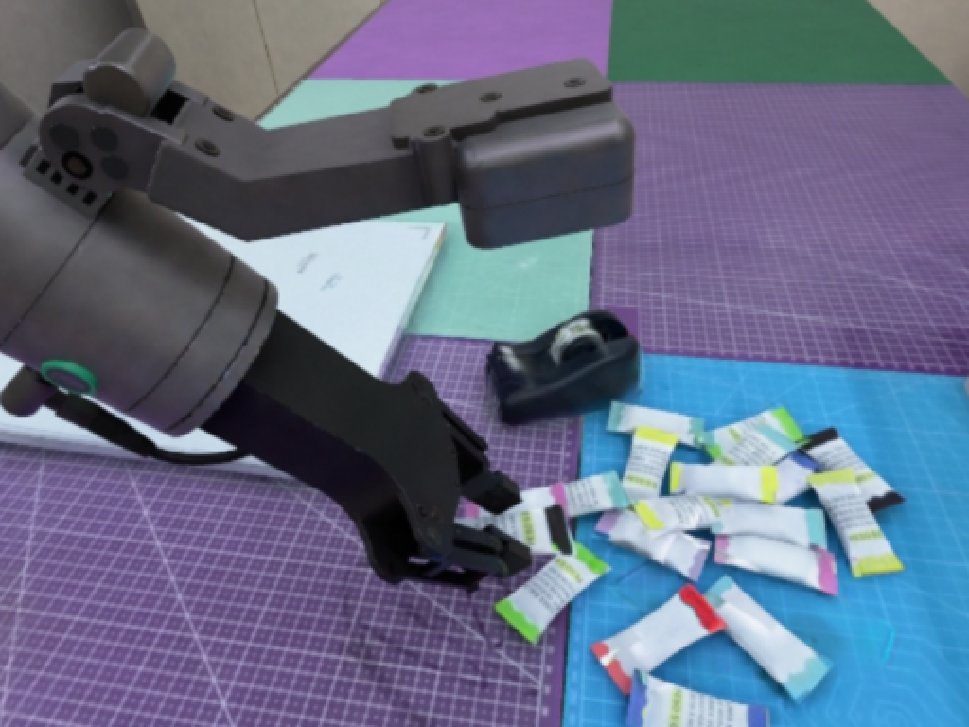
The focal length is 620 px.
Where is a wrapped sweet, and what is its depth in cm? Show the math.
Position in the image: (691, 549)
Edges: (600, 517), (704, 562)
Size in pixels = sqrt((704 - 600)**2 + (562 - 517)**2) = 113 px
True size ~ 6.0 cm
Distance from the camera = focal length * true size / size in pixels = 620 * 6.0 / 113 = 32.9 cm
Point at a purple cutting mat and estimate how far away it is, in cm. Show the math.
Position in the image: (440, 38)
Edges: (356, 33), (609, 30)
Size in pixels = sqrt((609 - 356)**2 + (33 - 30)**2) = 253 px
True size ~ 44.4 cm
Distance from the camera = focal length * true size / size in pixels = 620 * 44.4 / 253 = 108.8 cm
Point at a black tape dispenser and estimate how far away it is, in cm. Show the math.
Position in the image: (547, 385)
Edges: (488, 395), (639, 345)
Size in pixels = sqrt((639 - 488)**2 + (395 - 345)**2) = 159 px
True size ~ 10.4 cm
Distance from the camera = focal length * true size / size in pixels = 620 * 10.4 / 159 = 40.6 cm
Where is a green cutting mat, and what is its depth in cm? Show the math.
Position in the image: (661, 27)
Edges: (611, 30), (900, 33)
Size in pixels = sqrt((900 - 611)**2 + (33 - 30)**2) = 289 px
True size ~ 44.6 cm
Distance from the camera = focal length * true size / size in pixels = 620 * 44.6 / 289 = 95.7 cm
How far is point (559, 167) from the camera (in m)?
0.137
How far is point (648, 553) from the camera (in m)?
0.337
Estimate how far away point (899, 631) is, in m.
0.307
